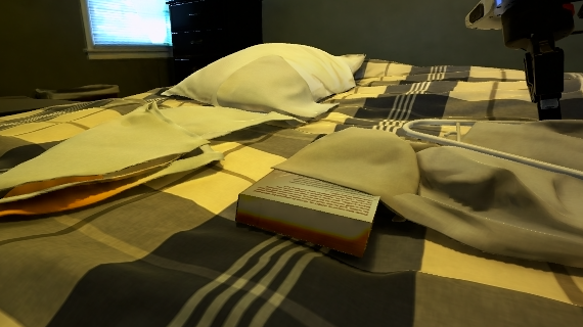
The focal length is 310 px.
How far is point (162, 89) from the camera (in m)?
0.944
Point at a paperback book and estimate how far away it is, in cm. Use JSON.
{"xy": [297, 197], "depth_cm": 24.5}
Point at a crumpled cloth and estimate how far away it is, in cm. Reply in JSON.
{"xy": [375, 159], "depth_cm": 30.2}
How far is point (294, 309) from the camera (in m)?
0.158
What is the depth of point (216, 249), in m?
0.213
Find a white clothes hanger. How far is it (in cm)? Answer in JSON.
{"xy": [469, 146], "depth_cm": 30.7}
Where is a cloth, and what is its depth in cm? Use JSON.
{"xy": [129, 144], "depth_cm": 38.1}
